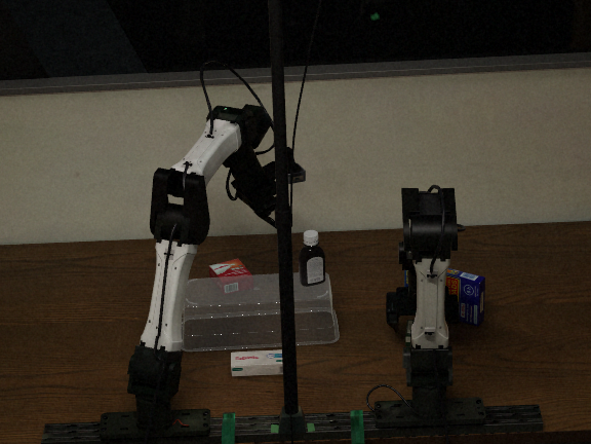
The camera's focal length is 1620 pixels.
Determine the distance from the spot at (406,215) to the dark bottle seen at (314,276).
The straight-line distance between the spot at (406,215) and the dark bottle seen at (314,276) is 1.6 feet.

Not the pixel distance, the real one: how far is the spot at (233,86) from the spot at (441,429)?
The distance from the spot at (233,86) to the spot at (441,429) is 3.1 feet.

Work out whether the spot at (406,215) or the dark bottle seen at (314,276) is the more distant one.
Given the spot at (406,215) and the dark bottle seen at (314,276), the farther one from the lens is the dark bottle seen at (314,276).

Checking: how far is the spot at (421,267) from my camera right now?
Relative to the camera, the spot at (421,267) sits at a depth of 9.1 feet.

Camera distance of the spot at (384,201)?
The spot at (384,201) lies at roughly 11.9 feet from the camera.

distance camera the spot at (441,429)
As far as I can tell, the spot at (441,429) is 9.6 feet from the camera.

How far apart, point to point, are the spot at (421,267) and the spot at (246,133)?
The straight-line distance between the spot at (421,267) and the spot at (246,133) is 1.5 feet.

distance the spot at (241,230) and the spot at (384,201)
The spot at (241,230) and the spot at (384,201) sit about 1.1 feet from each other.

